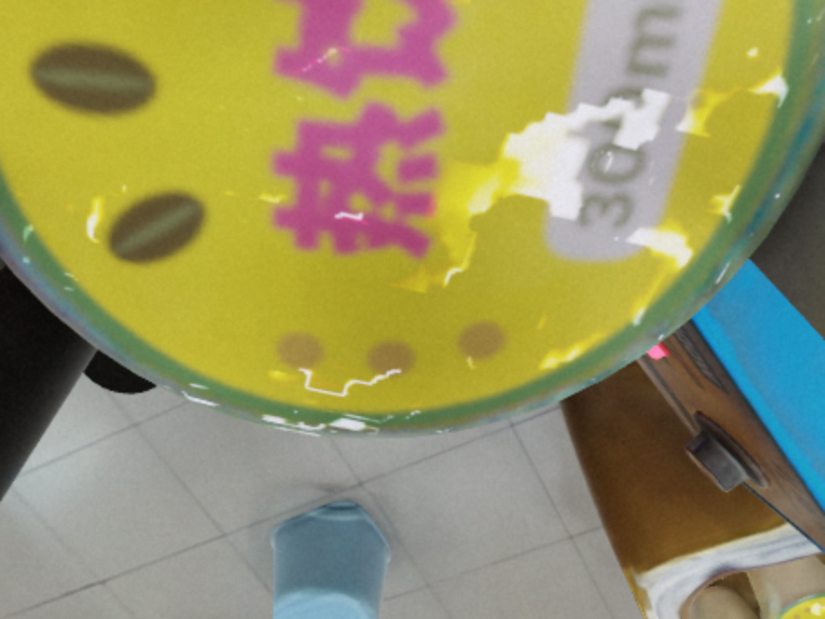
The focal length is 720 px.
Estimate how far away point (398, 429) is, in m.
0.091
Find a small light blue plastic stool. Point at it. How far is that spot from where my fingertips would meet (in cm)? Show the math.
Where the fingertips would meet: at (382, 178), depth ≈ 8.7 cm
Small light blue plastic stool: at (353, 561), depth ≈ 159.9 cm
Forward = object depth - fingertip depth = 159.9 - 8.7 = 151.2 cm
Right of the fingertips ≈ -2.1 cm
Down from the fingertips ≈ 65.6 cm
Straight-line distance = sqrt(forward^2 + right^2 + down^2) = sqrt(151.2^2 + (-2.1)^2 + 65.6^2) = 164.8 cm
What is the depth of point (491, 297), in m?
0.079
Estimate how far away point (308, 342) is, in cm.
8.3
